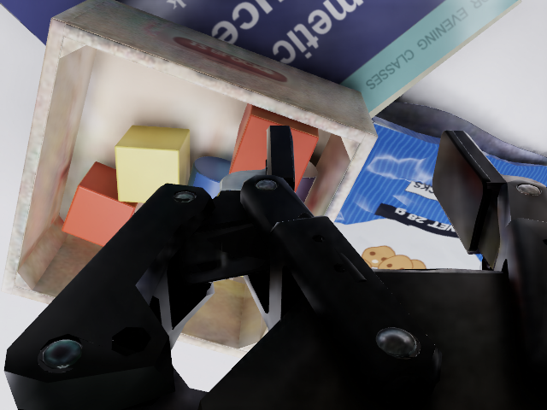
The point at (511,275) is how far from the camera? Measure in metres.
0.097
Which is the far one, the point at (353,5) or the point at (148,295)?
point at (353,5)
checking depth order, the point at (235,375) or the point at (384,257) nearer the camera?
point at (235,375)
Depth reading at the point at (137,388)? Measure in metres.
0.078
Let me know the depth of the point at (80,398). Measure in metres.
0.076
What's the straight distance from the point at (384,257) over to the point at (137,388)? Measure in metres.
0.271
